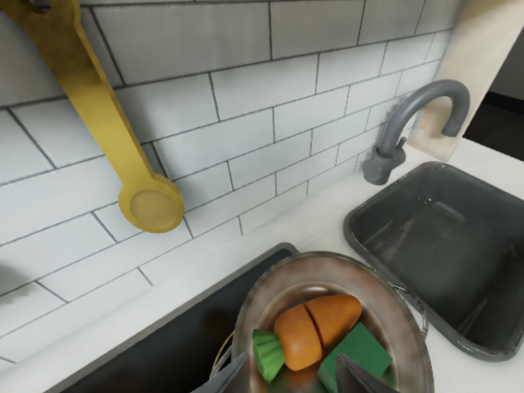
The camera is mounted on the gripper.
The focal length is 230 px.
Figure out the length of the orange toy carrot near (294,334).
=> Looks like 87 mm.
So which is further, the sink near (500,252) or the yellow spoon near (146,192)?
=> The sink sits farther back.
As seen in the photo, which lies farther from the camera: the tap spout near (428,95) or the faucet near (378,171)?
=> Looks like the faucet.
